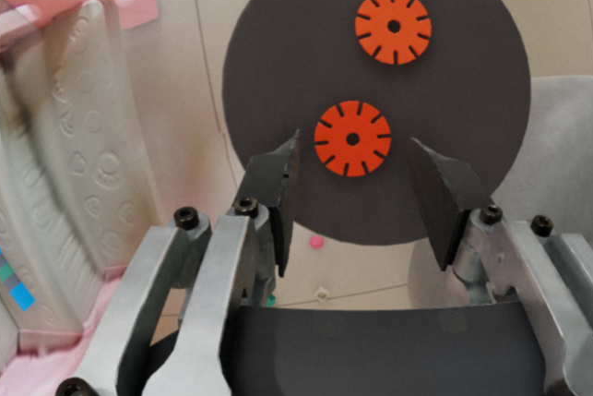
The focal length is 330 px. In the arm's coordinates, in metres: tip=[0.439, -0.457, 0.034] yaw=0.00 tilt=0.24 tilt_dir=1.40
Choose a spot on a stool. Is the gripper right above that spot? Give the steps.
Stool: pixel (269, 84)
Going straight down, the gripper lands at: (350, 135)
Gap right in the picture ~ -0.035 m
Gap up in the picture ~ 0.022 m
Picture right, in the arm's axes = (cos(yaw), sin(yaw)) = (cos(0.00), sin(0.00)) = (1.000, 0.000)
Picture up, in the arm's axes = (-sin(yaw), cos(yaw)) = (0.000, 1.000)
Move = gap right * picture right + gap up * picture up = -0.035 * (1.000, 0.000) + 0.022 * (0.000, 1.000) = (-0.035, 0.022) m
Target = tip + move = (0.439, -0.457) + (-0.035, 0.022) = (0.404, -0.435) m
Length of the move = sqrt((-0.035)**2 + 0.022**2) = 0.041 m
Lined up (within 0.02 m)? 0.041 >= 0.02, so no
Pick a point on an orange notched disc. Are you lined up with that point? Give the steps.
Orange notched disc: pixel (379, 29)
Going straight down, the gripper lands at: (350, 135)
Gap right in the picture ~ 0.010 m
Gap up in the picture ~ 0.047 m
Picture right, in the arm's axes = (cos(yaw), sin(yaw)) = (cos(0.00), sin(0.00)) = (1.000, 0.000)
Picture up, in the arm's axes = (-sin(yaw), cos(yaw)) = (0.000, 1.000)
Move = gap right * picture right + gap up * picture up = 0.010 * (1.000, 0.000) + 0.047 * (0.000, 1.000) = (0.010, 0.047) m
Target = tip + move = (0.439, -0.457) + (0.010, 0.047) = (0.449, -0.410) m
Length of the move = sqrt(0.010**2 + 0.047**2) = 0.048 m
Lined up (within 0.02 m)? 0.048 >= 0.02, so no
